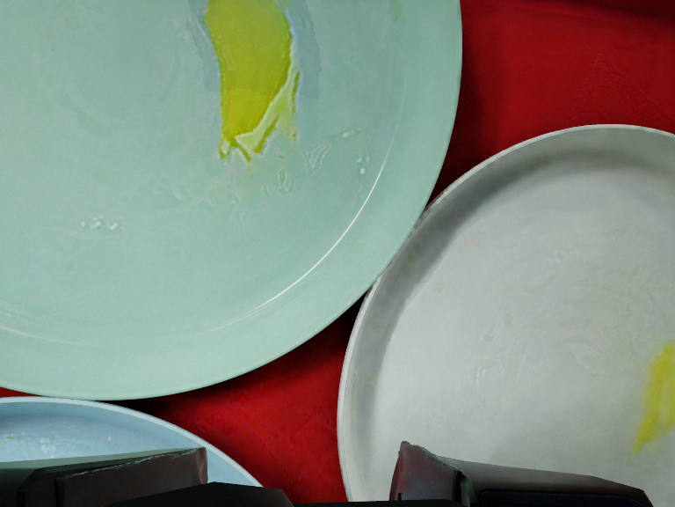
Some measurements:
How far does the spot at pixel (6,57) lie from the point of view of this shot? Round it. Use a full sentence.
The camera sees the spot at pixel (6,57) at a depth of 18 centimeters.
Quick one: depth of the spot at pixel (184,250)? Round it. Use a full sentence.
The z-distance from the camera to the spot at pixel (184,250) is 20 centimeters.
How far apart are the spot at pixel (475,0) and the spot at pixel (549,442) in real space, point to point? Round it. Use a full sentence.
Measured point to point, the spot at pixel (475,0) and the spot at pixel (549,442) are 16 centimeters apart.
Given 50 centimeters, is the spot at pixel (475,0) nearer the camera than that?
yes
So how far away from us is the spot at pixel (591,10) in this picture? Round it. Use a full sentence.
In this image, the depth of the spot at pixel (591,10) is roughly 23 centimeters.
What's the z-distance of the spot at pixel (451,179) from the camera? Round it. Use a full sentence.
The distance from the camera to the spot at pixel (451,179) is 23 centimeters.
